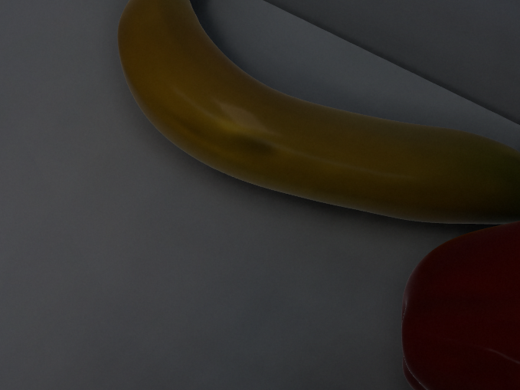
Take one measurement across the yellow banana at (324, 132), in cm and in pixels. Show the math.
Actual span ≈ 15.1 cm
Edges: (128, 1), (459, 223)
Apparent span = √((459 - 128)² + (223 - 1)²) = 399 px
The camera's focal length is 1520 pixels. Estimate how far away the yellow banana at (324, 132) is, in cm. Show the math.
Depth = focal length · actual span / apparent span = 1520 · 15.1 / 399 = 57.5 cm
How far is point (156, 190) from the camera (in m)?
0.576
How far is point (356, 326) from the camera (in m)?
0.535
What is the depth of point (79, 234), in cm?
56.6
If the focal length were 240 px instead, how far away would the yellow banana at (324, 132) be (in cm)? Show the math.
Depth = focal length · actual span / apparent span = 240 · 15.1 / 399 = 9.1 cm
